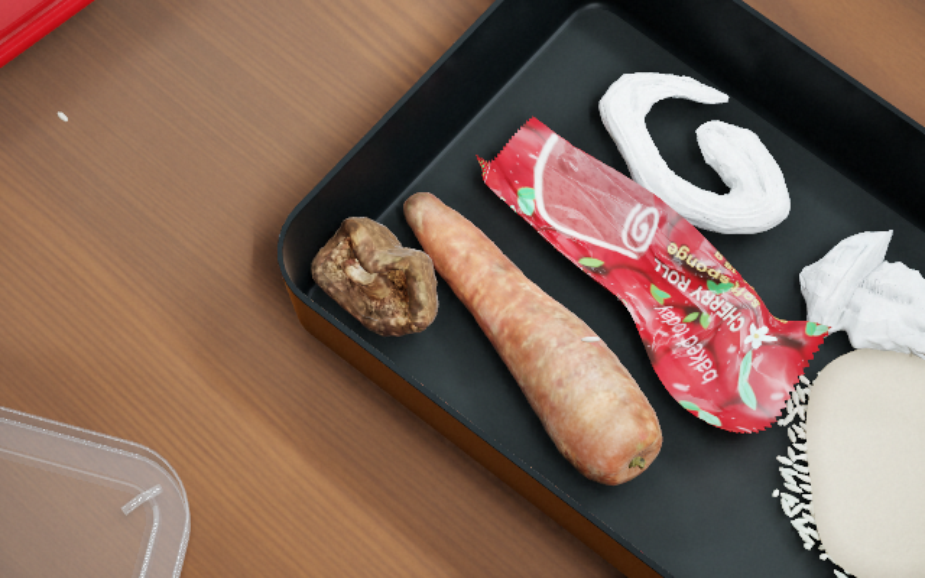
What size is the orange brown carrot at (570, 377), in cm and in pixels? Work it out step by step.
Actual size ≈ 11.0 cm
Endpoints: (459, 213), (637, 475)
Size in the image = √((637 − 459)² + (475 − 213)²) = 317 px
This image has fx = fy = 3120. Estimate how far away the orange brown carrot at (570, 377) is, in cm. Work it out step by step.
Depth = focal length × actual size ÷ size in the image = 3120 × 11.0 ÷ 317 = 108.3 cm
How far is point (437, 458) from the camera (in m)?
1.045
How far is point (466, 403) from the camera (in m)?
1.052
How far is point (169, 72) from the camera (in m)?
1.109
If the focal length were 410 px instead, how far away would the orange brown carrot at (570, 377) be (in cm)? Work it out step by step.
Depth = focal length × actual size ÷ size in the image = 410 × 11.0 ÷ 317 = 14.2 cm
